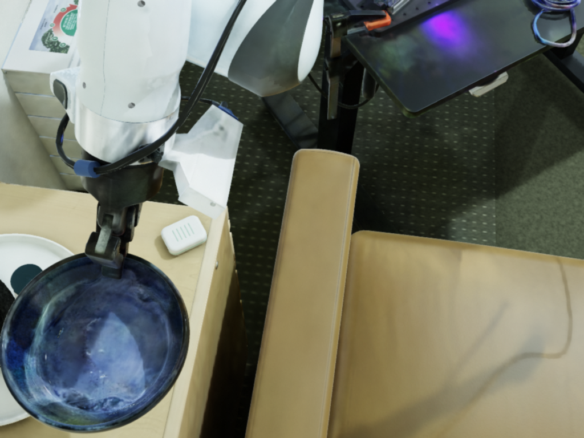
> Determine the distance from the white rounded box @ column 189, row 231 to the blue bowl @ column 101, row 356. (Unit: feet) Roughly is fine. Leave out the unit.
1
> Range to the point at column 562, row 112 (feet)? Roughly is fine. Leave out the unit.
7
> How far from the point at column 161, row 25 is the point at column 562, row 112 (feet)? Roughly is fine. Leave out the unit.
6
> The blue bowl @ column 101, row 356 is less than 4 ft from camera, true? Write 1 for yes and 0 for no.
1
